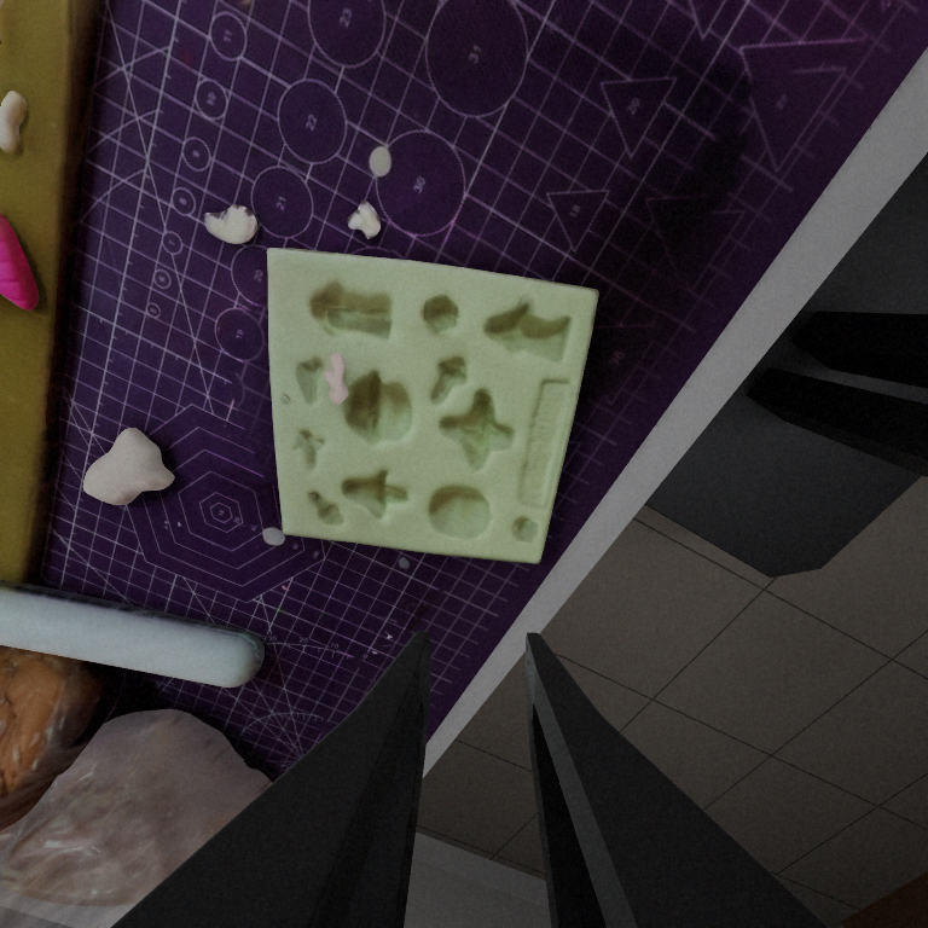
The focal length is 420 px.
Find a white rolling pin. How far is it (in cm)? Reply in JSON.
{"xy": [71, 615], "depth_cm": 19.4}
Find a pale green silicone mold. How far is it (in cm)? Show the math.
Pixel: (400, 453)
Opposite edges: (270, 387), (571, 426)
Size in the image = sqrt((571 - 270)**2 + (426 - 387)**2) = 304 px
True size ~ 11.2 cm
Depth = focal length * true size / size in the image = 420 * 11.2 / 304 = 15.5 cm
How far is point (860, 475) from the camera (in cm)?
70.3
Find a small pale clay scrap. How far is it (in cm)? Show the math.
Pixel: (226, 226)
Opposite edges: (209, 232), (256, 218)
Size in the image = sqrt((256 - 209)**2 + (232 - 218)**2) = 49 px
True size ~ 1.8 cm
Depth = focal length * true size / size in the image = 420 * 1.8 / 49 = 15.4 cm
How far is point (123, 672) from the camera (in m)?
0.222
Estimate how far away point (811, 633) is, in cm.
112.4
